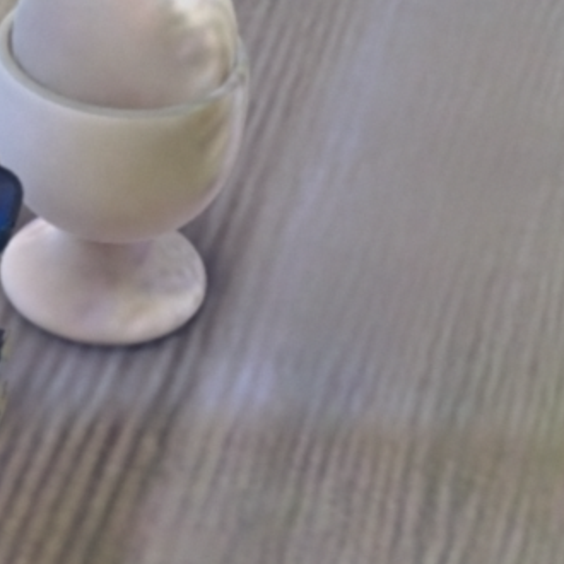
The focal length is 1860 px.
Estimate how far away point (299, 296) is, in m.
0.39
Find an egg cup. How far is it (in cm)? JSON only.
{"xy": [120, 274], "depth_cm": 36.7}
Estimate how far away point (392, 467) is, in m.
0.35
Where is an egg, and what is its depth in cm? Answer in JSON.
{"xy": [156, 41], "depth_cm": 32.7}
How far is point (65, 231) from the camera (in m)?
0.35
